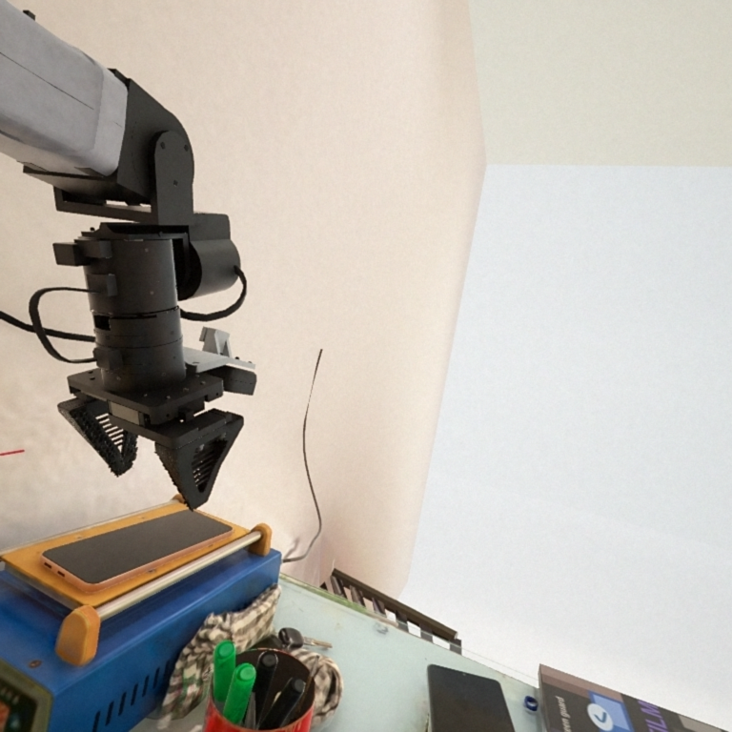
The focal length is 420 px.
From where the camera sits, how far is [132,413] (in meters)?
0.288

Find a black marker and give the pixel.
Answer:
(274, 722)

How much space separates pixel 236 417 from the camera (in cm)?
33.0

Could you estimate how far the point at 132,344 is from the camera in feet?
0.943

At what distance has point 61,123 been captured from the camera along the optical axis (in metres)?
0.202

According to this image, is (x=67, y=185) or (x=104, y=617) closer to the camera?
(x=67, y=185)

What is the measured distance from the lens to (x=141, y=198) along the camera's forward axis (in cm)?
26.0

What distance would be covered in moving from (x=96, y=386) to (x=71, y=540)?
188 millimetres

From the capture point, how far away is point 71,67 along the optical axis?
201 mm

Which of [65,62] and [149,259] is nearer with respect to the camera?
[65,62]

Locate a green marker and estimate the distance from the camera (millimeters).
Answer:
(239,697), 234 millimeters

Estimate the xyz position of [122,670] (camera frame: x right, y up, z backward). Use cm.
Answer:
(-18.0, -22.5, -30.8)

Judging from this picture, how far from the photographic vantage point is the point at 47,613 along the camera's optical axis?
329 millimetres

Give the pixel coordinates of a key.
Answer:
[283, 640]

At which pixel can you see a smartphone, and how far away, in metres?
[130,555], 0.368 metres

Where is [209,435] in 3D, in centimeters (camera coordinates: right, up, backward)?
(-11.3, -5.0, -30.0)

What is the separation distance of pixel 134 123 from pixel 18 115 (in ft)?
0.204

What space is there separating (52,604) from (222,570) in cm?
14.5

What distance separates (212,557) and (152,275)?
0.280m

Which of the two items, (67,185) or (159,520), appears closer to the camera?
(67,185)

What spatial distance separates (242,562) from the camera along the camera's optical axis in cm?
46.1
